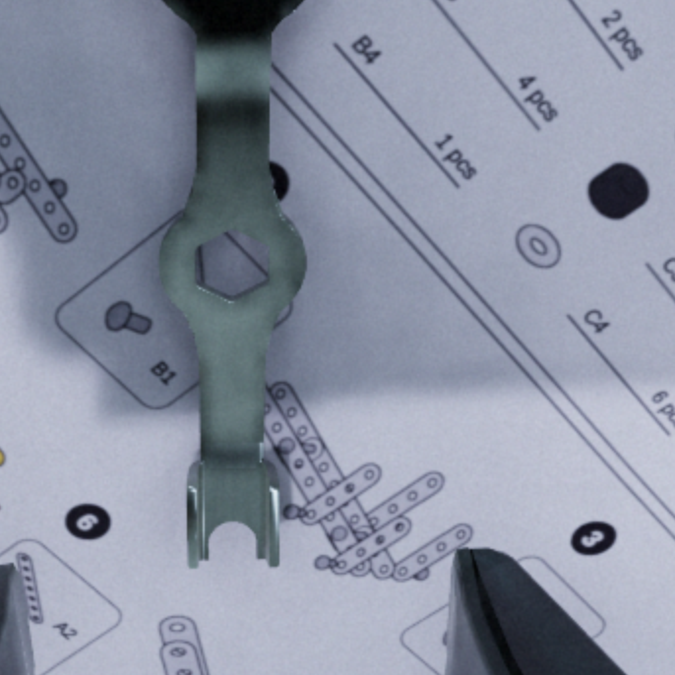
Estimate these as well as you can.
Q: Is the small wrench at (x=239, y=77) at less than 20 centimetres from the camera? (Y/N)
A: Y.
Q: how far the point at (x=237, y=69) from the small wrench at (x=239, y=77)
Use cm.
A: ~0.1 centimetres.
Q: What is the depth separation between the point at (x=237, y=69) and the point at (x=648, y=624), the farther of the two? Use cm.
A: ~4.3 centimetres.
